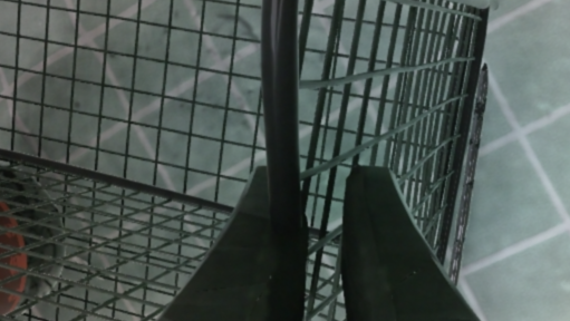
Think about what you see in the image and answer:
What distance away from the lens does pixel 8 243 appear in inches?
11.82

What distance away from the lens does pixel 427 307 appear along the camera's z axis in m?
0.089

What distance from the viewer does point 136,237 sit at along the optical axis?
37.1 centimetres

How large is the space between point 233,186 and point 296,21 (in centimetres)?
26.8

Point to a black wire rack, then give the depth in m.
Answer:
(276,55), 0.087 m

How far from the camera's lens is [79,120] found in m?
0.371

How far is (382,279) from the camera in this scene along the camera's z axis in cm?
9.5

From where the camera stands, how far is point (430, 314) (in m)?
0.088

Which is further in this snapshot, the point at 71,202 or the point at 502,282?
the point at 71,202

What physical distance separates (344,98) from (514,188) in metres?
0.204

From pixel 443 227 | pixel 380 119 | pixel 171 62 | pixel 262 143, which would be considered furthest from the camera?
pixel 262 143

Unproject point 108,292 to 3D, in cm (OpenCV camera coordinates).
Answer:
(-4.2, 3.2, 20.2)

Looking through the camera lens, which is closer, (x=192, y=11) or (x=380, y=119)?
(x=380, y=119)

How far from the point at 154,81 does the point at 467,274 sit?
152 mm

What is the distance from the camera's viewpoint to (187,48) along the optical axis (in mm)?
348

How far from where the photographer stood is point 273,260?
3.89 inches

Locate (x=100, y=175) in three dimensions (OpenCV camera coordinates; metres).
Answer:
(-0.069, 0.006, 0.317)

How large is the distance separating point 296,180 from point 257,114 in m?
0.200
